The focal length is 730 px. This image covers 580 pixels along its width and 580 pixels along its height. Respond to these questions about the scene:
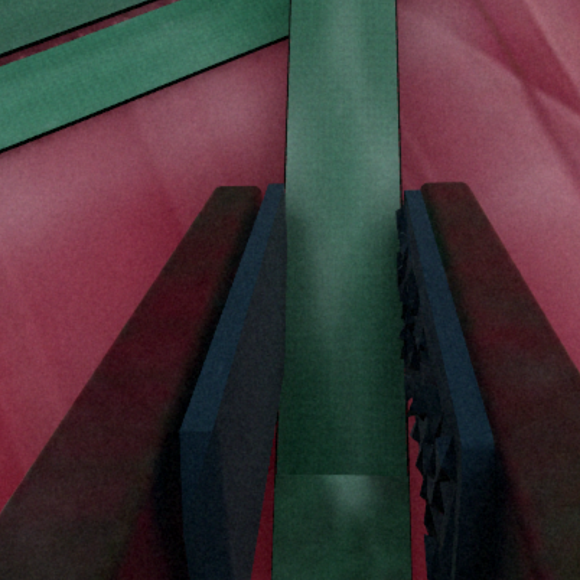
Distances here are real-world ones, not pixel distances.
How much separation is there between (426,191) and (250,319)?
1.42 inches

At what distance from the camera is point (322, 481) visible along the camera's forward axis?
8.3 centimetres

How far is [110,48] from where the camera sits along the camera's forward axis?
13.1cm

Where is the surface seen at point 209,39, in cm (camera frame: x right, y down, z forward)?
(-1.5, -4.6, 13.3)

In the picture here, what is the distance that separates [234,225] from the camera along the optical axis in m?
0.078

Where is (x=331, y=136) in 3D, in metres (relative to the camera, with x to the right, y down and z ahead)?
(0.006, -0.021, 0.098)

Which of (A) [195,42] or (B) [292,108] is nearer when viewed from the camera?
(B) [292,108]

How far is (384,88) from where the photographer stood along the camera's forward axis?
10.0 centimetres

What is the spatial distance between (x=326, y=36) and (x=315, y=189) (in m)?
0.024

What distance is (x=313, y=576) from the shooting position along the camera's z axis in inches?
3.16

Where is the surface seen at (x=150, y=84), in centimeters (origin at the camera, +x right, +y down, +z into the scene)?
(-2.5, -3.7, 13.0)

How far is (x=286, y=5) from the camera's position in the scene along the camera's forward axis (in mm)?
137

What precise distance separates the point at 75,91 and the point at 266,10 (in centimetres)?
3.8

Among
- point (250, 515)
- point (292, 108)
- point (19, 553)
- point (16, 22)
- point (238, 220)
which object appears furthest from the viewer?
point (16, 22)

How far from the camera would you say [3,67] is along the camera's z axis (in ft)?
0.421

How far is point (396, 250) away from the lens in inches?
3.63

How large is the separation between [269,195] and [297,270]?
0.037 ft

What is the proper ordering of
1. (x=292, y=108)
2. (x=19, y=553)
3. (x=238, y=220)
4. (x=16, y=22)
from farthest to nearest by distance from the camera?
1. (x=16, y=22)
2. (x=292, y=108)
3. (x=238, y=220)
4. (x=19, y=553)

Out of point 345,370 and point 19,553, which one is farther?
point 345,370

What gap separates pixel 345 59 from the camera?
10.2 cm

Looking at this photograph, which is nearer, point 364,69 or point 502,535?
point 502,535
